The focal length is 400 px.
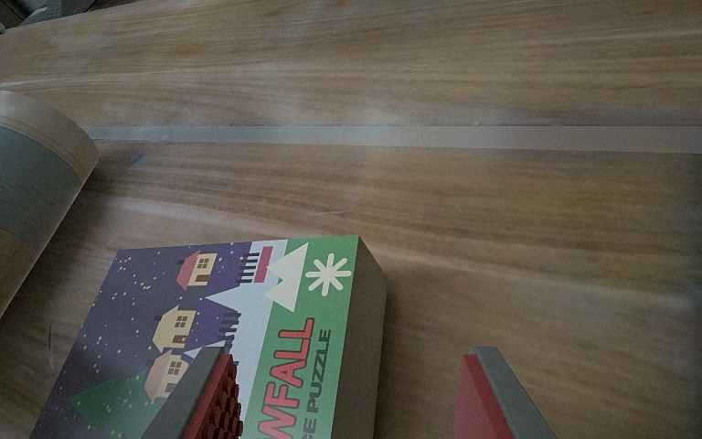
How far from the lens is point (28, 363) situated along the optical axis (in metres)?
0.288

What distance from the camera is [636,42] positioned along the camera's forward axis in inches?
9.86

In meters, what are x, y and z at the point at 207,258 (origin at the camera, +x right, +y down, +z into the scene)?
(-0.073, 0.020, 0.206)

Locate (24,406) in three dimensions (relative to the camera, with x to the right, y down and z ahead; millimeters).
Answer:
(-217, 124, 268)

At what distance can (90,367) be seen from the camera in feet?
0.638

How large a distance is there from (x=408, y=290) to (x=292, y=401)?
0.089 metres

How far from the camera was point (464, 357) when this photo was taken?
85 mm

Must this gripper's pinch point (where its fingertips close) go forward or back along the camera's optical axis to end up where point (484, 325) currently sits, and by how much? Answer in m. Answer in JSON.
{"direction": "forward", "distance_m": 0.103}

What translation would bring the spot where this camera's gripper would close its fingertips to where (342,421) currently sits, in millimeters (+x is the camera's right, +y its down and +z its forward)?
(-3, 36, 59)

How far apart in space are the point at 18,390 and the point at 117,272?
14.3cm

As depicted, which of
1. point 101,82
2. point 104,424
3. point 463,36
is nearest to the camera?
point 104,424

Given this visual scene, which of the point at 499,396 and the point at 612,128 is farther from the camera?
the point at 612,128

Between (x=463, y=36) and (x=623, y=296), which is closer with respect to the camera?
(x=623, y=296)

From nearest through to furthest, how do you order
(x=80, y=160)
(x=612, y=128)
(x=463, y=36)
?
(x=612, y=128)
(x=463, y=36)
(x=80, y=160)

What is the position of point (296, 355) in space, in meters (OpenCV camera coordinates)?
(-0.022, 0.054, 0.160)

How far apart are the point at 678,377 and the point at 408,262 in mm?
123

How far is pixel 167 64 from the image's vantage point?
18.42 inches

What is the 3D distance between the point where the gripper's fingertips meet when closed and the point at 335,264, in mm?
88

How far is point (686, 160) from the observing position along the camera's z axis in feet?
0.661

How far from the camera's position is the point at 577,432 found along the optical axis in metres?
0.160

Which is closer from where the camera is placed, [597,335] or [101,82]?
[597,335]

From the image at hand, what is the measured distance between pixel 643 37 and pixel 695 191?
4.61 inches

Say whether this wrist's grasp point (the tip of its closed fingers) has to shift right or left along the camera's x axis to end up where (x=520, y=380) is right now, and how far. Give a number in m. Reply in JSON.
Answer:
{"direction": "right", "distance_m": 0.074}

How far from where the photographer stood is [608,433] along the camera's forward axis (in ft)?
0.513

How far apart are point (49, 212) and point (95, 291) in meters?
0.083

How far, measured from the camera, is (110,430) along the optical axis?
172 millimetres

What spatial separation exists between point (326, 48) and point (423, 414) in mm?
312
